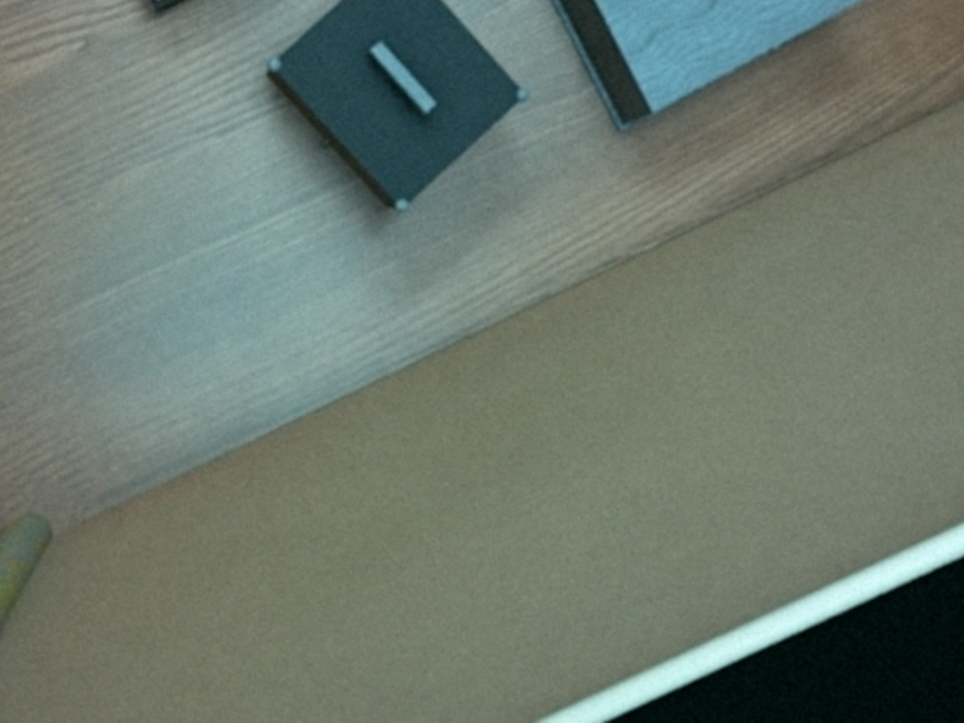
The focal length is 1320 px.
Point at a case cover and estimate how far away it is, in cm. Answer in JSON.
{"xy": [359, 59], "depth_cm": 107.6}
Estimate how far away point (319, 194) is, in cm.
118.5
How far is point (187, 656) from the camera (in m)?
0.708
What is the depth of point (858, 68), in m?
1.219
